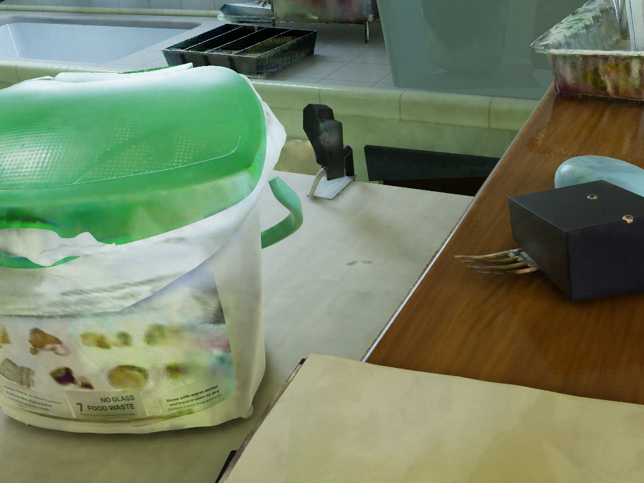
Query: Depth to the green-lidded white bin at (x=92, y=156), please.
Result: From the lens, the green-lidded white bin at (x=92, y=156) is about 47.7 cm away.
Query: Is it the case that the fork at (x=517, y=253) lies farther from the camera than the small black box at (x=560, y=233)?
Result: Yes
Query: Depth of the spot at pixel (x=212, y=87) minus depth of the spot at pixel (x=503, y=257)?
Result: Along the optical axis, the spot at pixel (x=212, y=87) lies beyond the spot at pixel (x=503, y=257) by 8.7 cm.
